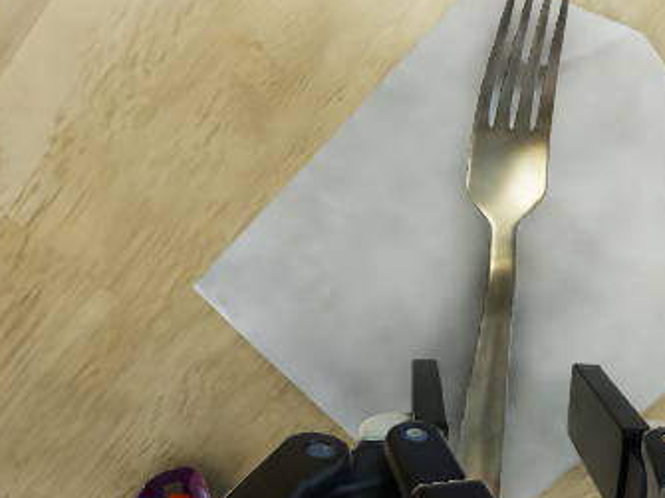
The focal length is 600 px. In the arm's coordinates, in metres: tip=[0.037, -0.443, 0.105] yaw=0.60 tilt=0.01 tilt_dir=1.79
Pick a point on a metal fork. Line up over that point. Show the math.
Metal fork: at (517, 165)
Going straight down, the gripper lands at: (481, 343)
Offset right in the image ~ 0.010 m
Offset up in the image ~ 0.060 m
Image right, in the arm's axes = (cos(yaw), sin(yaw)) = (cos(0.60), sin(0.60)) = (0.825, 0.565)
Image up, in the arm's axes = (-sin(yaw), cos(yaw)) = (-0.565, 0.825)
Move = offset right * image right + offset up * image up = 0.010 * (0.825, 0.565) + 0.060 * (-0.565, 0.825) = (-0.026, 0.055) m
New position = tip + move = (0.037, -0.443) + (-0.026, 0.055) = (0.011, -0.388) m
Length of the move = sqrt((-0.026)**2 + 0.055**2) = 0.061 m
Lined up to begin with (within 0.02 m)? 0.061 >= 0.02, so no
